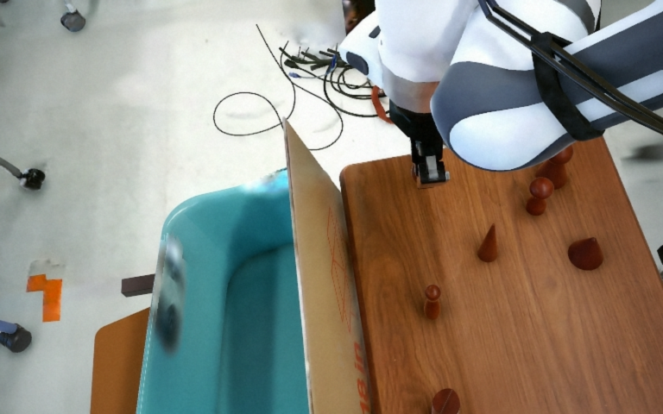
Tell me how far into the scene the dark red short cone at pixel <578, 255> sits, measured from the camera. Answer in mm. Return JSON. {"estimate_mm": 747}
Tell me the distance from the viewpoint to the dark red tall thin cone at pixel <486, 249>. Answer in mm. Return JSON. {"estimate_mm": 753}
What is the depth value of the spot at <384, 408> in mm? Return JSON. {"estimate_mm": 706}
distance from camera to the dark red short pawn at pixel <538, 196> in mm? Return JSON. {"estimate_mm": 752}
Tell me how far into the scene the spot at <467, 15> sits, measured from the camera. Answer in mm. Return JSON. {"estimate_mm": 515}
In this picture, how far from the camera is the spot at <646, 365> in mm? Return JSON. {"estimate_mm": 694}
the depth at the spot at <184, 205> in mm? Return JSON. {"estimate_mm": 836}
